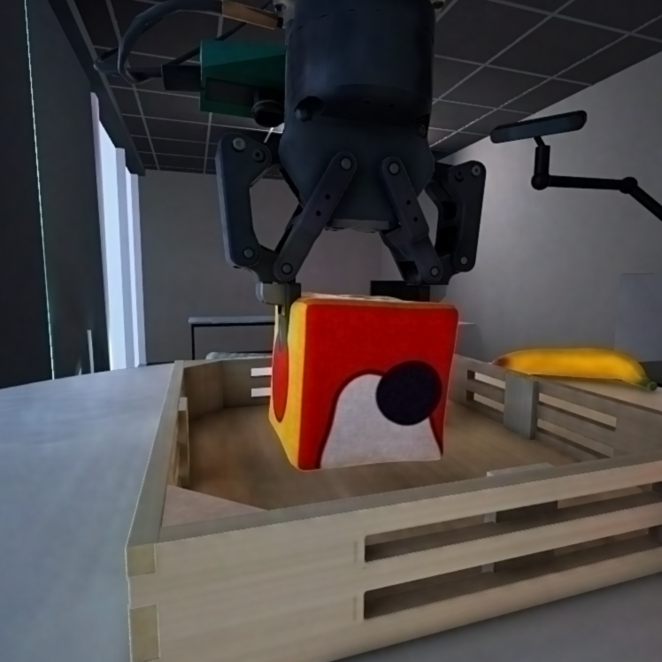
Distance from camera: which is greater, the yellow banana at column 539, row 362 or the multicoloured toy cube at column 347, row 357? The yellow banana.
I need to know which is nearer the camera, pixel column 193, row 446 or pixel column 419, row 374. Pixel column 419, row 374.
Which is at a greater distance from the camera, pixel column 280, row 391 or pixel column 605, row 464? Pixel column 280, row 391.
